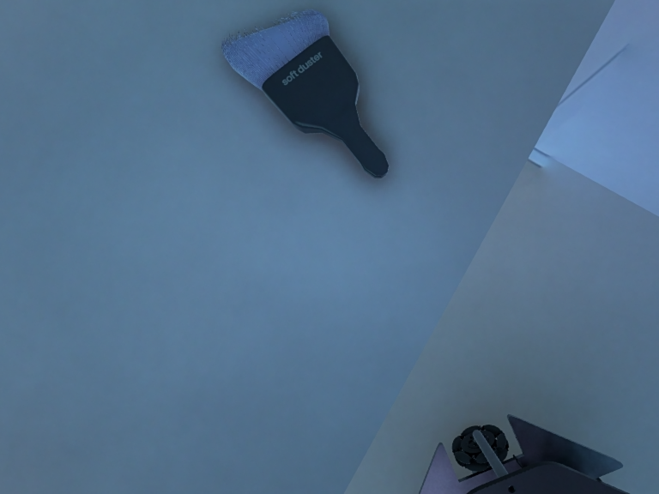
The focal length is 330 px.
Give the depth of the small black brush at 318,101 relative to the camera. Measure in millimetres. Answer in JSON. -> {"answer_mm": 162}
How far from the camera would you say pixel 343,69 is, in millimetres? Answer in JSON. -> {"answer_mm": 162}
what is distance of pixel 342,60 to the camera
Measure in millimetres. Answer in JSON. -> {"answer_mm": 163}
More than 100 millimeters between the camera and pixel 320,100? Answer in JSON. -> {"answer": true}
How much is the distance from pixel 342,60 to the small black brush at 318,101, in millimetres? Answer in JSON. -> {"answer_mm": 24}
